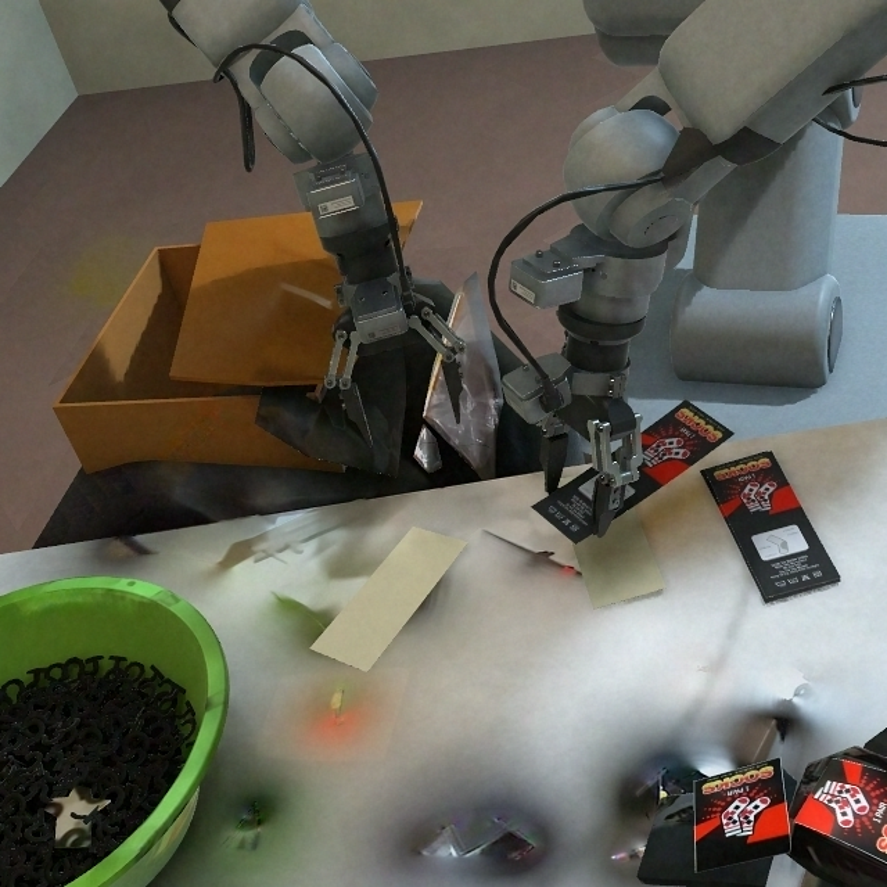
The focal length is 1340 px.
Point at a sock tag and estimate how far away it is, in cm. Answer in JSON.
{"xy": [801, 559], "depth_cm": 113.8}
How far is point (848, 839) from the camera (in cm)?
88.6
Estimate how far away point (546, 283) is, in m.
0.969
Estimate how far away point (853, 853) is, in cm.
88.3
